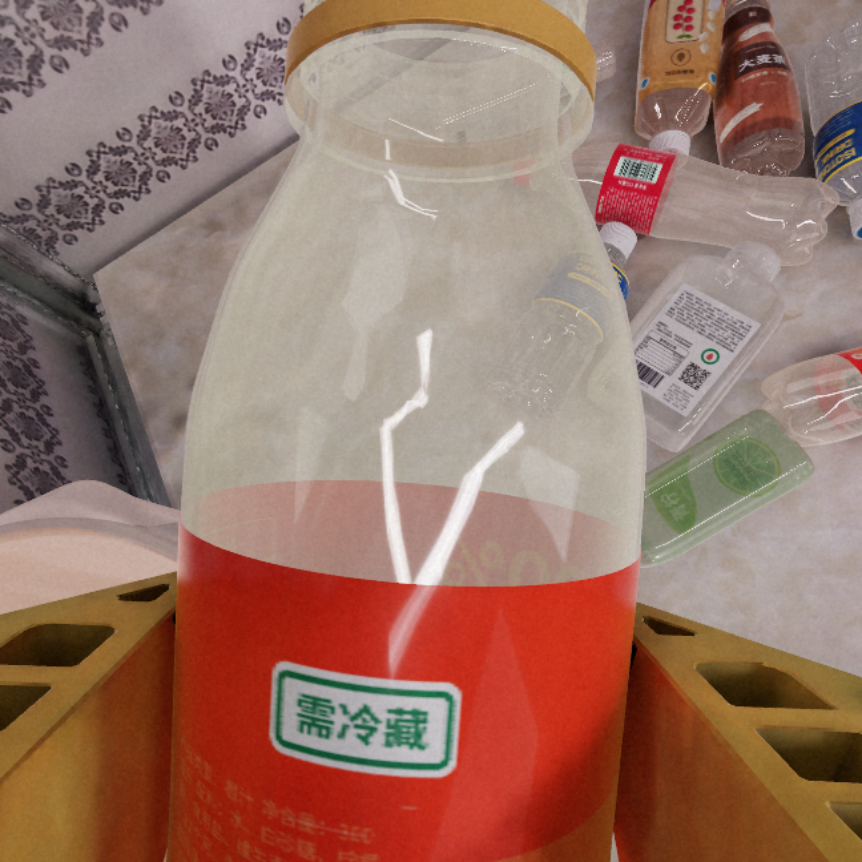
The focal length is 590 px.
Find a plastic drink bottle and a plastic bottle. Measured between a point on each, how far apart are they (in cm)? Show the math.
Plastic drink bottle: at (673, 91), depth ≈ 46.5 cm
Plastic bottle: at (373, 353), depth ≈ 5.3 cm
Gap across the image ≈ 34.0 cm
Depth gap = 46.5 - 5.3 = 41.2 cm
Total distance = √(gap across the image² + depth gap²) = √(34.0² + 41.2²) = 53.4 cm
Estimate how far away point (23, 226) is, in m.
0.580
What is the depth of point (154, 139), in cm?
57.0
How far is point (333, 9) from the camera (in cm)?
6.2
